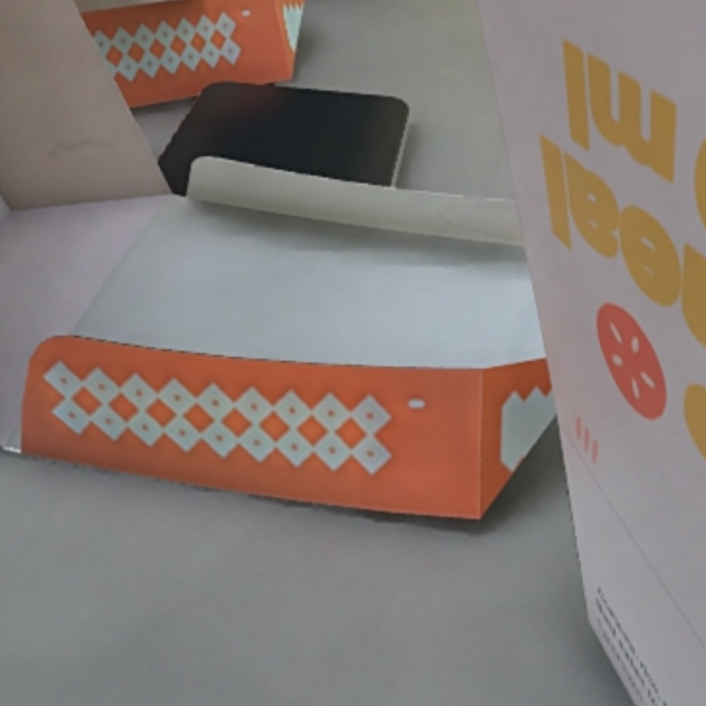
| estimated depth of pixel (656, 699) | 18.8 cm |
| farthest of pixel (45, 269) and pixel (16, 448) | pixel (45, 269) |
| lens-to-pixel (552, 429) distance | 27.5 cm |
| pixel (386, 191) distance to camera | 30.0 cm |
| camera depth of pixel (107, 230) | 32.6 cm |
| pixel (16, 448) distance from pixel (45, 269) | 6.7 cm |
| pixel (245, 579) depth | 23.3 cm |
